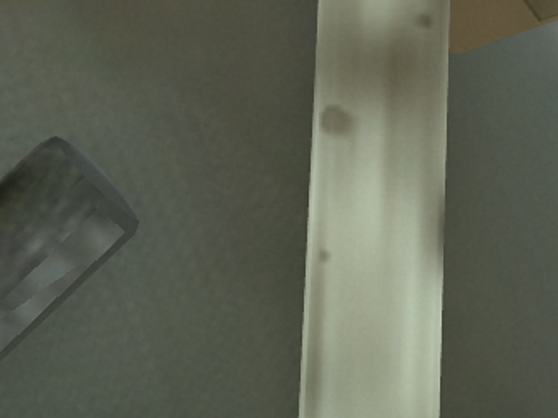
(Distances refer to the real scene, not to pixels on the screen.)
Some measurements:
(1) Measure the spot at (x=440, y=262) to the spot at (x=487, y=148), straight line. No need to be exact.
Solution: The 3D distance between the spot at (x=440, y=262) and the spot at (x=487, y=148) comes to 1 inch.
(2) What is the distance between the camera and the spot at (x=440, y=262)? No need to be exact.
Solution: The distance between the lens and the spot at (x=440, y=262) is 6 inches.
(3) What's the depth of the spot at (x=527, y=332) in this frame? No need to be exact.
Solution: The spot at (x=527, y=332) is at a depth of 7 inches.
(4) i need the depth for the spot at (x=384, y=299)
No need to be exact.
Solution: The range from the camera to the spot at (x=384, y=299) is 6 inches.
